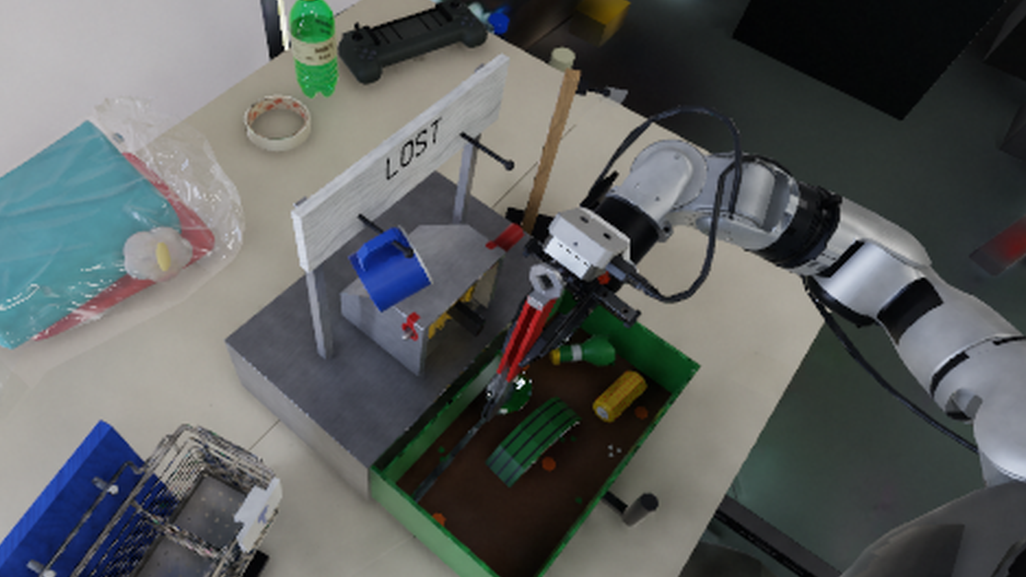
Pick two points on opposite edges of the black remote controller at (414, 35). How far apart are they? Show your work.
Actual size ≈ 21.4 cm
Endpoints: (341, 61), (474, 14)
Size in the image = √((474 - 341)² + (61 - 14)²) = 141 px
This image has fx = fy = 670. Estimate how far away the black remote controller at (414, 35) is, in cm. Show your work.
Depth = focal length × actual size / size in the image = 670 × 21.4 / 141 = 101.7 cm
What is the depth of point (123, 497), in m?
0.497
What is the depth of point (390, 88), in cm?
95.1
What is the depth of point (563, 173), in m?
0.889
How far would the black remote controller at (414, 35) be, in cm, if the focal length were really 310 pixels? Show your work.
Depth = focal length × actual size / size in the image = 310 × 21.4 / 141 = 47.0 cm
